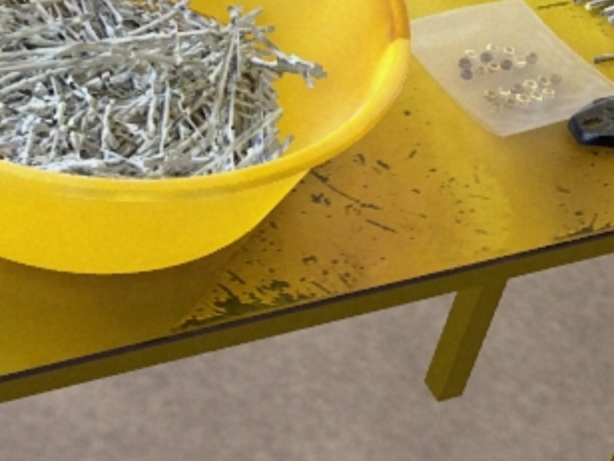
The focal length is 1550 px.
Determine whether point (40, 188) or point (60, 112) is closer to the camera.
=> Point (40, 188)
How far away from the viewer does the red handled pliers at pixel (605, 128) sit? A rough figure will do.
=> 75 cm
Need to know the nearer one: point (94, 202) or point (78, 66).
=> Point (94, 202)
